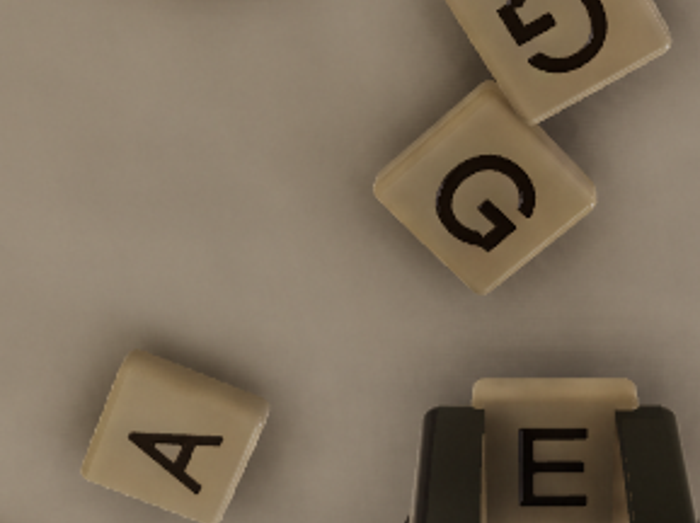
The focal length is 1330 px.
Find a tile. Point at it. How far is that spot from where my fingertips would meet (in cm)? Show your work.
Where the fingertips would meet: pixel (553, 472), depth ≈ 16.0 cm
Tile: pixel (194, 434), depth ≈ 16.8 cm
Ahead = object depth − fingertip depth = 16.8 − 16.0 = 0.8 cm
Right of the fingertips ≈ -4.5 cm
Down from the fingertips ≈ -0.3 cm
Total distance = √(ahead² + right² + down²) = √(0.8² + (-4.5)² + (-0.3)²) = 4.6 cm
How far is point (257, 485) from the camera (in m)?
0.177
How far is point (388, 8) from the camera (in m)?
0.149
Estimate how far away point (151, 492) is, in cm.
17.2
